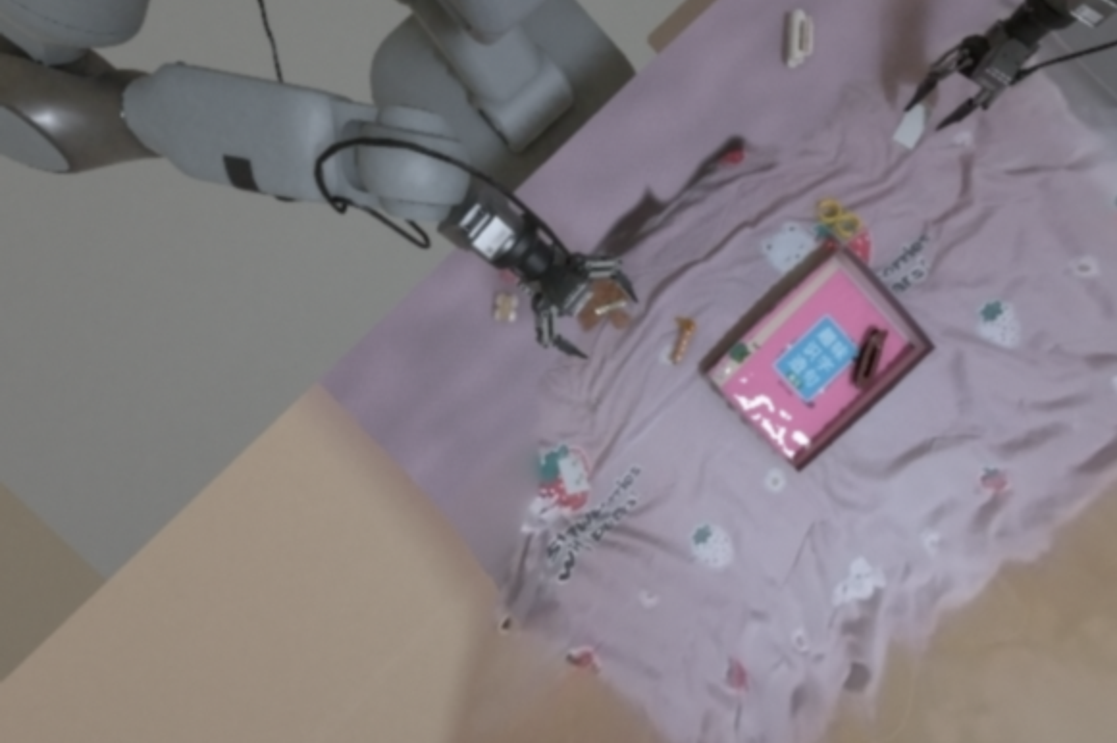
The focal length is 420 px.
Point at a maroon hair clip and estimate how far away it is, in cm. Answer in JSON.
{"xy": [863, 376], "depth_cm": 73.0}
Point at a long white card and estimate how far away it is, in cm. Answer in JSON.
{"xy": [908, 139], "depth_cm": 73.1}
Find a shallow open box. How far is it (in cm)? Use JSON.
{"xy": [856, 414], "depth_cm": 72.7}
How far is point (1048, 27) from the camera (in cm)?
53.0
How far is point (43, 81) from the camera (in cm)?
35.5
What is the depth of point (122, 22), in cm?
32.5
